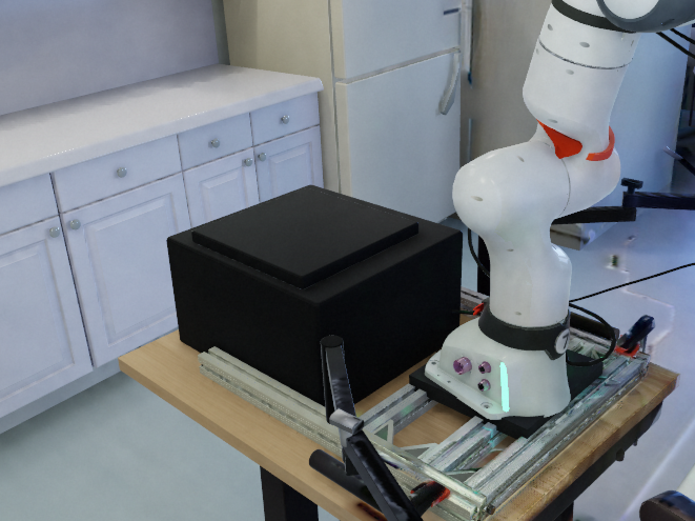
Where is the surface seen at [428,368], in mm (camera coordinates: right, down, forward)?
(127, 171, 1229)

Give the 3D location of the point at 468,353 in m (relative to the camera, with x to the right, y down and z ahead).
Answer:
(0.179, 0.137, 1.158)

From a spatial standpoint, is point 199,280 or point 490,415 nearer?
point 490,415

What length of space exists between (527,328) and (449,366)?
0.172 meters

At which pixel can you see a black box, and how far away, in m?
(354, 253), 1.221 m

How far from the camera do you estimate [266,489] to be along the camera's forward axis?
1745 mm

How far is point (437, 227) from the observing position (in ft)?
4.462

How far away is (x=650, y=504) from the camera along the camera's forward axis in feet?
1.903

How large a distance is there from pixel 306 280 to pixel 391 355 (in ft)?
0.750

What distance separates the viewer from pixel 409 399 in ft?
3.939

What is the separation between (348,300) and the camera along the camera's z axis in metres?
1.164

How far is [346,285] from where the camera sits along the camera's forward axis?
117.0cm

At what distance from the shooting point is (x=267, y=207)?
1405mm

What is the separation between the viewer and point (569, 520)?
4.071 ft

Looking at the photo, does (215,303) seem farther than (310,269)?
Yes

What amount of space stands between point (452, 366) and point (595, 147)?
407 millimetres

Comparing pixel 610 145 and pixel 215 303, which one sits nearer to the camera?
pixel 610 145

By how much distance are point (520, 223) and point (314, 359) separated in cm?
37.8
